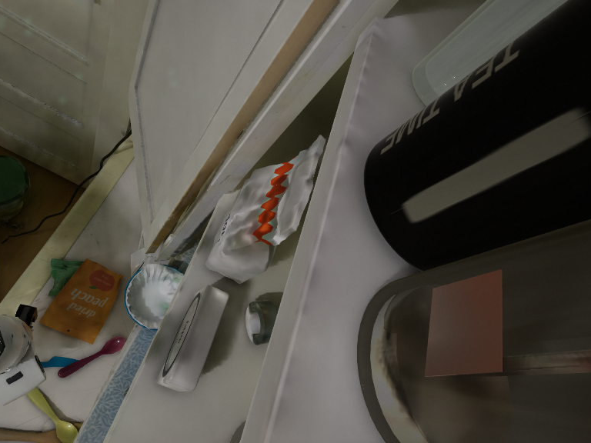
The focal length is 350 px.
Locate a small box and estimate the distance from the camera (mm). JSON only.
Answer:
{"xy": [200, 325], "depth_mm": 337}

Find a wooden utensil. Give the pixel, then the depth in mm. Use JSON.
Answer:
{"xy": [7, 435], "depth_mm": 724}

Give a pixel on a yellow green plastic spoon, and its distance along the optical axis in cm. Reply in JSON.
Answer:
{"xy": [62, 430], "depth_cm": 77.4}

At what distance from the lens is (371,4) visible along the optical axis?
239 millimetres

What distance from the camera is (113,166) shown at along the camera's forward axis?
1.06 metres

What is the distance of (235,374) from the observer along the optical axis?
391 mm

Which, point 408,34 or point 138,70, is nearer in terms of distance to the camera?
point 408,34

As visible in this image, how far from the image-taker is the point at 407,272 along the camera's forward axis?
16.8 centimetres

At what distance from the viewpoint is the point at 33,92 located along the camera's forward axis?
133.5 cm

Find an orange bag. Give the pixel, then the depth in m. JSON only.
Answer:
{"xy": [85, 287], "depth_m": 0.872}

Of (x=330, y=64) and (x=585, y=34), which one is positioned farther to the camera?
(x=330, y=64)

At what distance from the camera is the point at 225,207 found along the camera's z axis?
1.522 ft

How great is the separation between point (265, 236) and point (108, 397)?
45.7cm

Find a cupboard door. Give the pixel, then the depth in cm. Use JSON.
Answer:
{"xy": [228, 52], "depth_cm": 37.6}

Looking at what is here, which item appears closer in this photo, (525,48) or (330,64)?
(525,48)

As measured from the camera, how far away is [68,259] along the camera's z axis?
0.92 meters

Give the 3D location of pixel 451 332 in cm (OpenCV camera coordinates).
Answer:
(4.3, 3.1, 10.1)

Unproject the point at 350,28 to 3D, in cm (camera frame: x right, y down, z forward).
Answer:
(3.9, -13.8, 25.4)

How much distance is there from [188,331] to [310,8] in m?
0.29

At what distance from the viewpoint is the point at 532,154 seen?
112 millimetres

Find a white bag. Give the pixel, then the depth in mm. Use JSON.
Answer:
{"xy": [256, 241], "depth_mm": 334}

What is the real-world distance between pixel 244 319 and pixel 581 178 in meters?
0.37

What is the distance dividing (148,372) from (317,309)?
288 millimetres
